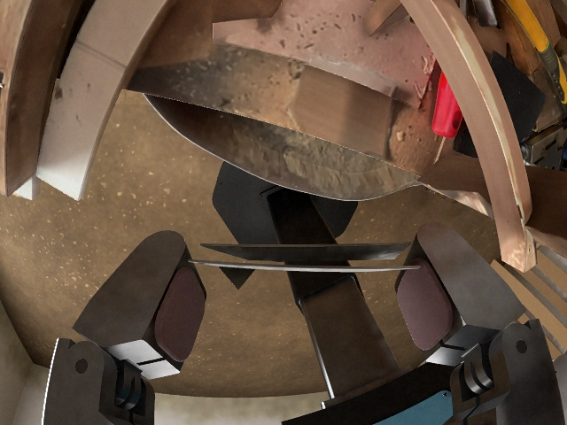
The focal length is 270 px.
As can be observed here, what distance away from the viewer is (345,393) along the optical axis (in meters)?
0.33

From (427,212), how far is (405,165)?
1486 mm

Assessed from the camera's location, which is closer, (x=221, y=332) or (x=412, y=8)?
(x=412, y=8)

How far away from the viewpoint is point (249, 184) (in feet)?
3.15

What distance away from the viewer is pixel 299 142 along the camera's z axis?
0.879 feet

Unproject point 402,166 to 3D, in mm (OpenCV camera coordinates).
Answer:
(118, -46, 245)

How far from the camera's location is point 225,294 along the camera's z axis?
5.032ft

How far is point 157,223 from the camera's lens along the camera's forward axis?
123.9 centimetres

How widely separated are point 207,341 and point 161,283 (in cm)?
195.8

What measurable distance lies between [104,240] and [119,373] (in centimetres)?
148.5

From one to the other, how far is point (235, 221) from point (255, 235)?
10.5 centimetres

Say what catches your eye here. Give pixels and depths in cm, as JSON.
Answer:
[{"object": "long whitish board", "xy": [128, 21], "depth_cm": 13.5}]

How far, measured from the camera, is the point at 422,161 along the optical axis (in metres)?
0.25

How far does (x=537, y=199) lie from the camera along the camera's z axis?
0.351ft

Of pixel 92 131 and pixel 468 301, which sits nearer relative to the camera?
pixel 468 301

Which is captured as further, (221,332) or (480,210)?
(221,332)

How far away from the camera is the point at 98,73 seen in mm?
149

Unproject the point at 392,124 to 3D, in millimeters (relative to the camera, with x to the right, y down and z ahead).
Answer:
(100, -81, 223)
